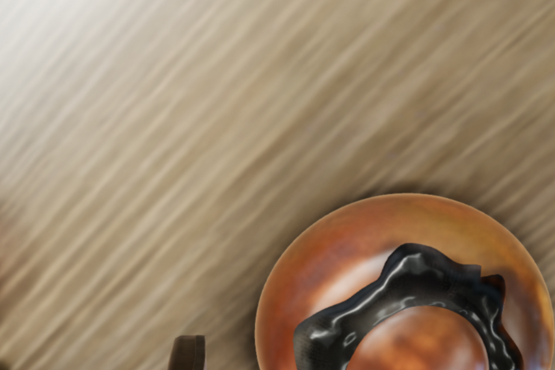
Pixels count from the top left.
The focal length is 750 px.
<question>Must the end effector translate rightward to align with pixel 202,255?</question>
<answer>no</answer>
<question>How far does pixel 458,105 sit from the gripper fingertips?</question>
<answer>around 56 millimetres</answer>
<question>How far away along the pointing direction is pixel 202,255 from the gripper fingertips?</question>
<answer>around 14 millimetres</answer>
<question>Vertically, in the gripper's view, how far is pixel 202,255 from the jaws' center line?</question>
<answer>up by 17 millimetres</answer>
